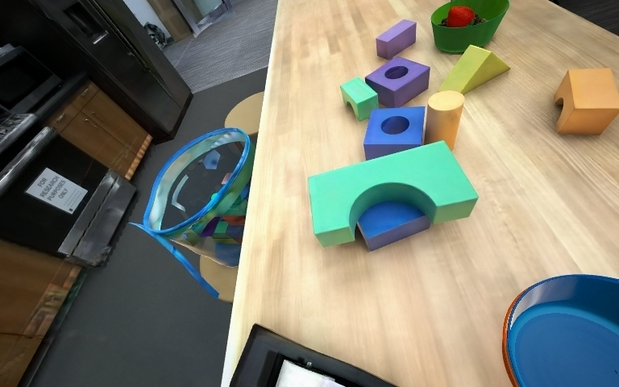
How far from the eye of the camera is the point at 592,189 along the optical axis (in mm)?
251

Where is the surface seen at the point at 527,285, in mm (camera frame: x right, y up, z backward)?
(203, -86, -223)

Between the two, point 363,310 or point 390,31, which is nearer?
point 363,310

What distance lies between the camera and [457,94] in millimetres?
281

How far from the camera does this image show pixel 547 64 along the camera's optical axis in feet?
1.20

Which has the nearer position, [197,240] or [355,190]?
[355,190]

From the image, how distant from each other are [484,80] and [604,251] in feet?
0.92

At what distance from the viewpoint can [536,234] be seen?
0.24 meters

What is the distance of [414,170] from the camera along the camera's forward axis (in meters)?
0.24

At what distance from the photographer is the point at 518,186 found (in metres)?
0.28

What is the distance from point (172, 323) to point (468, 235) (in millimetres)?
1678

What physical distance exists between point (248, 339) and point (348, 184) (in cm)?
17.6

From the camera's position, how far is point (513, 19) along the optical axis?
454 millimetres

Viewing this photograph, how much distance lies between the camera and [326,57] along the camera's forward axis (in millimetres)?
594

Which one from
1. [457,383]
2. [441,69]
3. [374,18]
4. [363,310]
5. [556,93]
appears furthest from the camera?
[374,18]

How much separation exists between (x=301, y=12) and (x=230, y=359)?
99.8 centimetres

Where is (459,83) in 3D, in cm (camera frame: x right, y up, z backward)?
(23.5, 17.3, -37.5)
